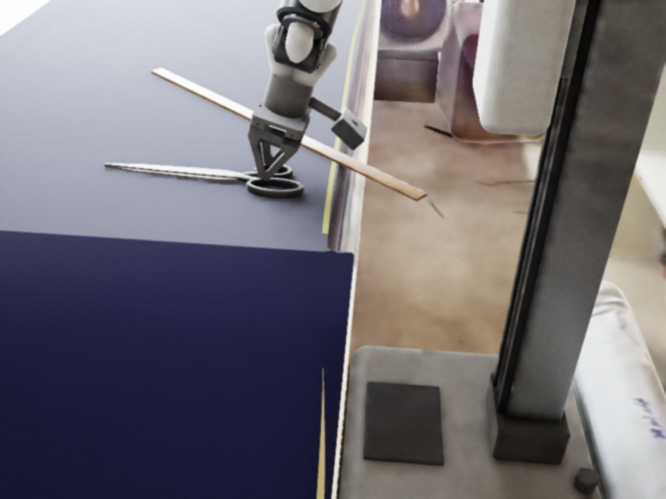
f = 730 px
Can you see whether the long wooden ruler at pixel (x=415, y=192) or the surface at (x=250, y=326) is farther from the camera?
the long wooden ruler at pixel (x=415, y=192)
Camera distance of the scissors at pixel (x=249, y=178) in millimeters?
989 millimeters
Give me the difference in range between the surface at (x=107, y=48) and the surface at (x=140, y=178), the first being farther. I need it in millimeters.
421 millimeters
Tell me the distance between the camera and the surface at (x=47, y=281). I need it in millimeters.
812 millimeters
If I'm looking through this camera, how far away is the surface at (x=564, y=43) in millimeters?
906 millimeters
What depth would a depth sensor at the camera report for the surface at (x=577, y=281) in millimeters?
1141 millimeters
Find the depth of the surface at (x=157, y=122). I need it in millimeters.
1150 millimeters
